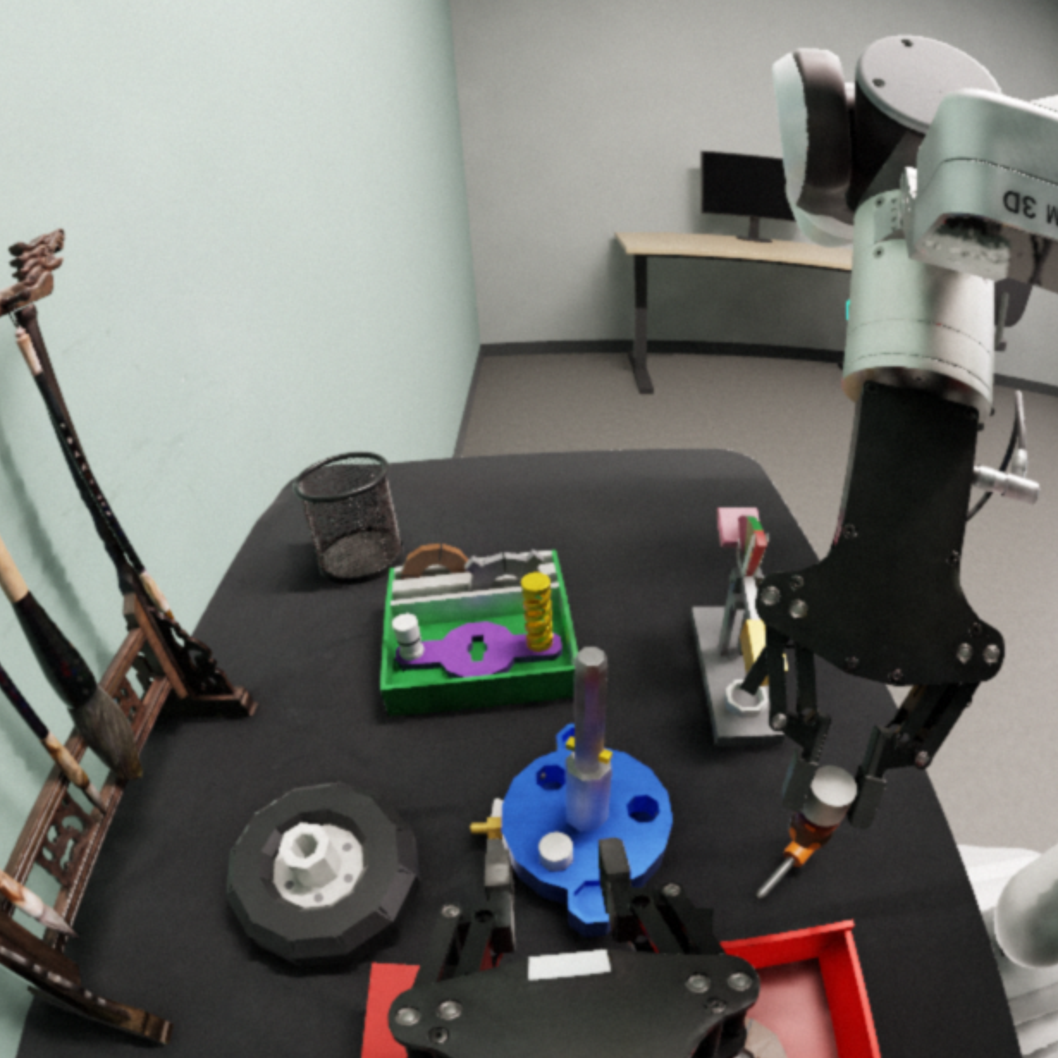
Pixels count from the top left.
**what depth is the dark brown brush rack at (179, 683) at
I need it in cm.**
41.9 cm

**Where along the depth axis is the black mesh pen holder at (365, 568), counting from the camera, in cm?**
57.5 cm

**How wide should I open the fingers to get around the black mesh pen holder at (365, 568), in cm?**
8.0 cm

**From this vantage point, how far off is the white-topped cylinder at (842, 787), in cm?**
19.0 cm

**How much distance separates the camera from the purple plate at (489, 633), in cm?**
46.8 cm

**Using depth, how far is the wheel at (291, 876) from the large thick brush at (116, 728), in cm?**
13.6 cm

